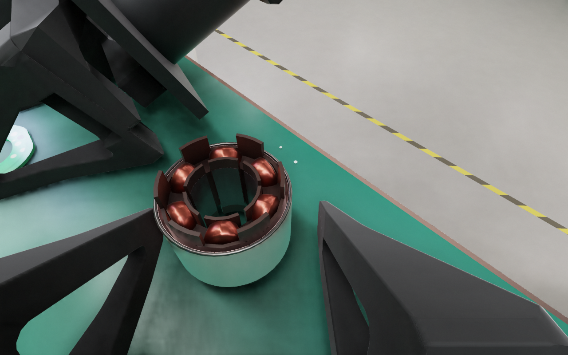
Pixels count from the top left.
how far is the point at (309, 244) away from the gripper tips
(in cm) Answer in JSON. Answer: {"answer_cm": 3.3}
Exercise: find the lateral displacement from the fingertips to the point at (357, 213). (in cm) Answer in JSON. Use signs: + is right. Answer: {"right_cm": 4.9}
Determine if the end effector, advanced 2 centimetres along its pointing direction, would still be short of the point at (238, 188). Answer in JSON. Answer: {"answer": false}
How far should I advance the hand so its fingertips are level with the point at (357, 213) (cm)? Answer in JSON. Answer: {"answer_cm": 2.0}
